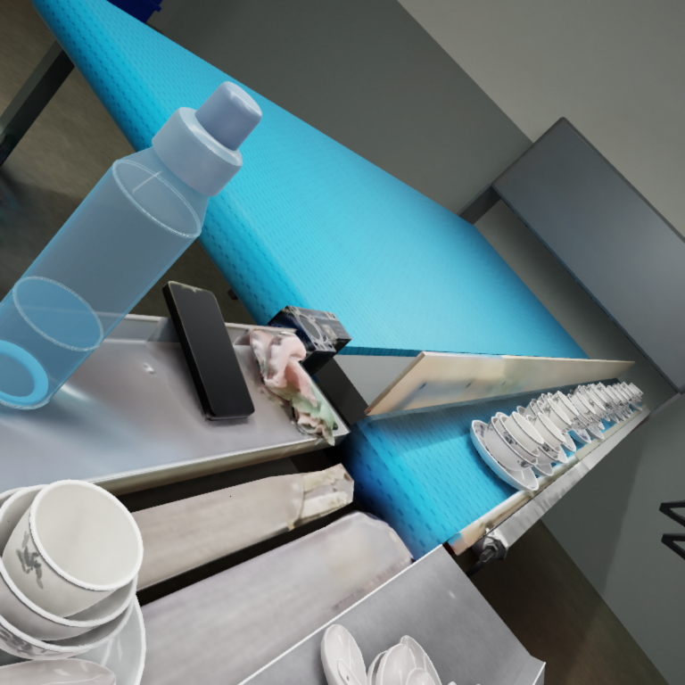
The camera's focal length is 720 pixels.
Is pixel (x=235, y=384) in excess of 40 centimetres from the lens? Yes
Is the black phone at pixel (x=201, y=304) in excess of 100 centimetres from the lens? No
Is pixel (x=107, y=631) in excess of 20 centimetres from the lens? Yes
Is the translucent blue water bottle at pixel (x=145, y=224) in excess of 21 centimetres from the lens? Yes
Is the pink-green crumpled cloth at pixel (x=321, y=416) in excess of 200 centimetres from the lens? No
